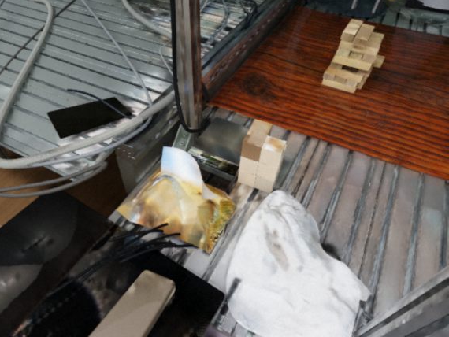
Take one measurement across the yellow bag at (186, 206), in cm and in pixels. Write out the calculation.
Physical size ~ 14.5 cm
Edge pixels: (147, 178), (220, 232)
Size in the image = sqrt((220 - 147)**2 + (232 - 178)**2) = 91 px
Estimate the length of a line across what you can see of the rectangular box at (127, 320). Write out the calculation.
Physical size ~ 5.1 cm
Edge pixels: (112, 307), (147, 336)
Size in the image = sqrt((147 - 112)**2 + (336 - 307)**2) = 45 px
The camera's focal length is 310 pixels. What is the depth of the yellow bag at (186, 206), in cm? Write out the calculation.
Depth = focal length * physical size / size in the image = 310 * 14.5 / 91 = 49.4 cm
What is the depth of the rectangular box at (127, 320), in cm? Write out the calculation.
Depth = focal length * physical size / size in the image = 310 * 5.1 / 45 = 35.1 cm
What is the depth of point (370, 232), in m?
0.465
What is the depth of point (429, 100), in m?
0.677
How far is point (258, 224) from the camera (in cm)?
45.8
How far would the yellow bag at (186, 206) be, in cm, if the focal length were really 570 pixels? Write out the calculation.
Depth = focal length * physical size / size in the image = 570 * 14.5 / 91 = 90.8 cm
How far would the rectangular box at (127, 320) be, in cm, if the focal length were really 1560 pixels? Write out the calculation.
Depth = focal length * physical size / size in the image = 1560 * 5.1 / 45 = 176.8 cm
